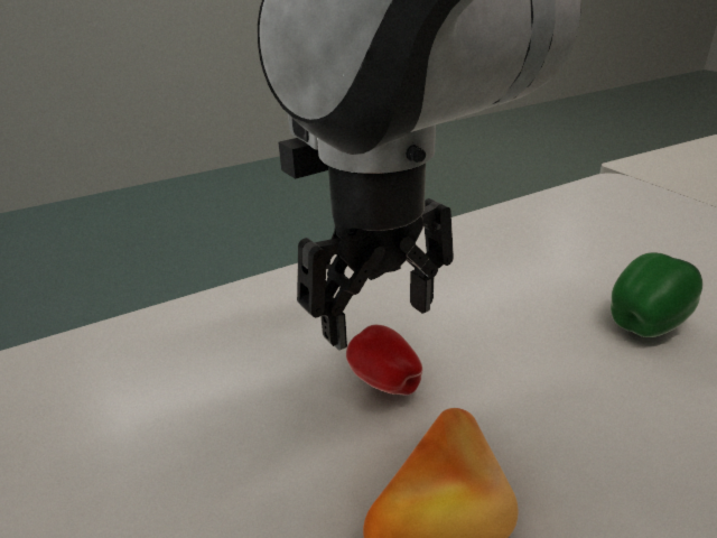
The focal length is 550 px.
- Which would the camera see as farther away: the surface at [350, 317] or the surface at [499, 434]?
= surface at [350, 317]
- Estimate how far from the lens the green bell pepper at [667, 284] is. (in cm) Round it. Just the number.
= 56
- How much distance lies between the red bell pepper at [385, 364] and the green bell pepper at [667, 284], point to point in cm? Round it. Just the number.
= 30
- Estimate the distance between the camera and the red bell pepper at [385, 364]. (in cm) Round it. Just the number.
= 49
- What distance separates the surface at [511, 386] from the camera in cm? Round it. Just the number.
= 54
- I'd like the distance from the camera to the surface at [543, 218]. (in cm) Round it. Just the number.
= 85
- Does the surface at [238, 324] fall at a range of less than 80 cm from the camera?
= yes
